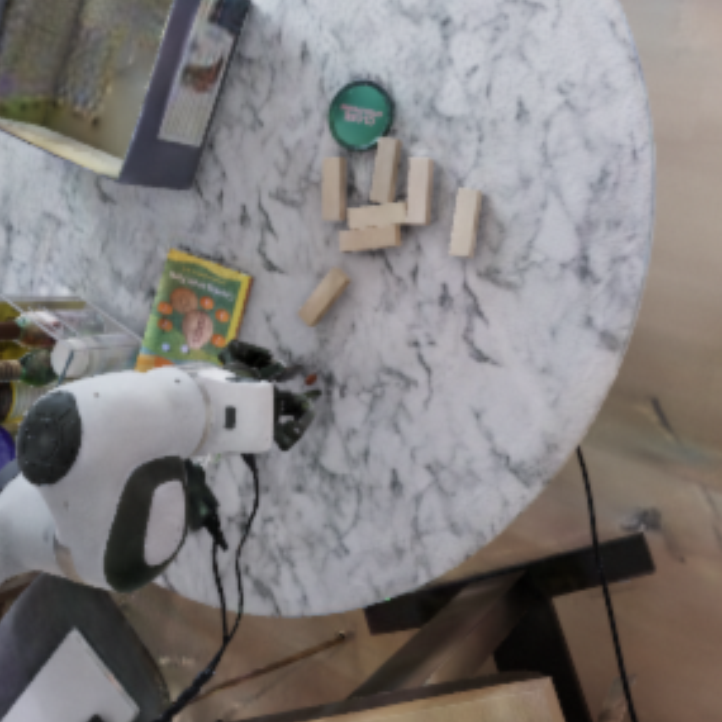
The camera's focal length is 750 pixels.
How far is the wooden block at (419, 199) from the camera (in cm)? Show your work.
Physical size: about 7.7 cm
Edge pixels: (418, 225), (422, 157)
Size in pixels = sqrt((422 - 418)^2 + (225 - 157)^2) = 68 px
Depth = focal length * physical size / size in pixels = 750 * 7.7 / 68 = 84.9 cm
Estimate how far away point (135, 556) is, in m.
0.595
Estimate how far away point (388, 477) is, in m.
0.866
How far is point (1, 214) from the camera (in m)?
1.137
